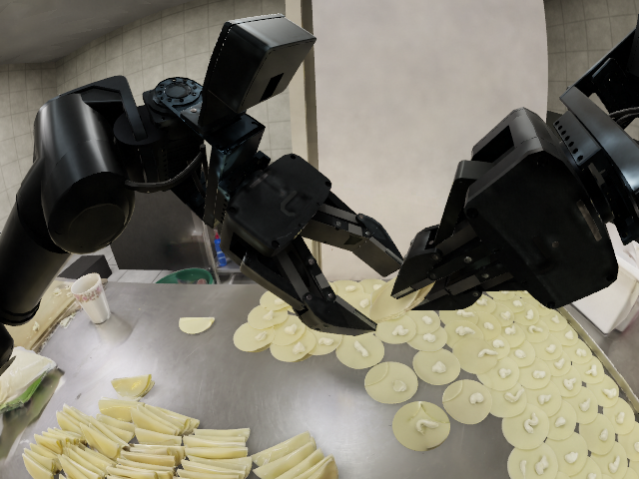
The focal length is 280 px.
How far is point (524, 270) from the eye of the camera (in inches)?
4.03

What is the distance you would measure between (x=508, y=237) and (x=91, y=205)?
22.7 cm

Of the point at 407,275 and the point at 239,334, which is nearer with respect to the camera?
the point at 407,275

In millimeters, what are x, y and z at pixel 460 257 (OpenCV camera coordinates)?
(73, 10, 133)

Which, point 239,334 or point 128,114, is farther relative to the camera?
point 239,334

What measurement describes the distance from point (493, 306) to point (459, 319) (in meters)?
0.104

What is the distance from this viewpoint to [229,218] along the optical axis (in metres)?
0.168

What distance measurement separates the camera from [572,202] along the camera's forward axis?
7.2cm

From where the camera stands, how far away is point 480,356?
0.430 m

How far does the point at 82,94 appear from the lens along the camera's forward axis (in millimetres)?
152

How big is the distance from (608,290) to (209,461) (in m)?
0.801

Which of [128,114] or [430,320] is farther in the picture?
[430,320]

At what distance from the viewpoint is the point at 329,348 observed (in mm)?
493

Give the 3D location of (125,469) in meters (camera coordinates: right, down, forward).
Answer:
(-0.268, 0.318, 0.229)

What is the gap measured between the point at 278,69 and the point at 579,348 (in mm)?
689

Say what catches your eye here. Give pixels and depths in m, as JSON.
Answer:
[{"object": "yellow filled dough wrapper", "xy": [464, 397], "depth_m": 0.363}, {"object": "dumpling", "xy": [300, 468], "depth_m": 0.277}]

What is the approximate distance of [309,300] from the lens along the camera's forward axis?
0.177m

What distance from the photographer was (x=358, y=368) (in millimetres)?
447
